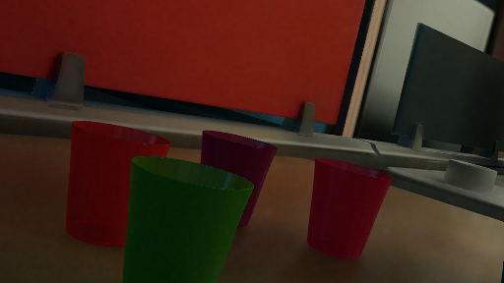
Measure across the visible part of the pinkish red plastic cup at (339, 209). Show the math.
Physical span ≈ 6.3 cm
Opposite edges: (311, 202), (375, 218)
Span in the image = sqrt((375 - 311)^2 + (218 - 202)^2) = 66 px
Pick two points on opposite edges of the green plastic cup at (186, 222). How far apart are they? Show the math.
Physical span ≈ 6.5 cm
Opposite edges: (127, 218), (237, 226)
Span in the image = sqrt((237 - 127)^2 + (226 - 218)^2) = 110 px
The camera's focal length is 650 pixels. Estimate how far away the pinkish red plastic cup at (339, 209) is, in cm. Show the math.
Depth = focal length * physical span / span in the image = 650 * 6.3 / 66 = 62.0 cm
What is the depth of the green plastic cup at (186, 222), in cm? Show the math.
Depth = focal length * physical span / span in the image = 650 * 6.5 / 110 = 38.4 cm
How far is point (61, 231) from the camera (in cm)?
50.0
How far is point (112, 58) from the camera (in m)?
1.019
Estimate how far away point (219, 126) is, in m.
1.212
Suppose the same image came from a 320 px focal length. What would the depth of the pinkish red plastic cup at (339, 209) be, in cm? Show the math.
Depth = focal length * physical span / span in the image = 320 * 6.3 / 66 = 30.5 cm
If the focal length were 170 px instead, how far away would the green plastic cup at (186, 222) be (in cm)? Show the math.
Depth = focal length * physical span / span in the image = 170 * 6.5 / 110 = 10.0 cm
